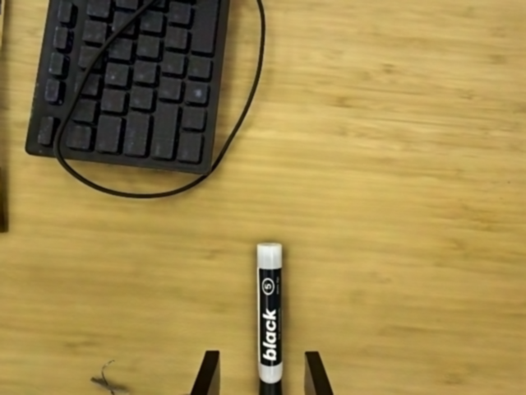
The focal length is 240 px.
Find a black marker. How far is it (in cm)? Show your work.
Position in the image: (274, 326)
Edge pixels: (269, 242), (270, 383)
Apparent size = sqrt((270 - 269)^2 + (383 - 242)^2) = 141 px
Real size ≈ 9.6 cm
Depth = focal length * real size / apparent size = 240 * 9.6 / 141 = 16.3 cm
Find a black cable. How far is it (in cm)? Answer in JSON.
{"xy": [136, 14], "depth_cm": 17.1}
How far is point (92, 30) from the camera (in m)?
0.172
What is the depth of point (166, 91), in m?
0.174
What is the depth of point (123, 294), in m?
0.187
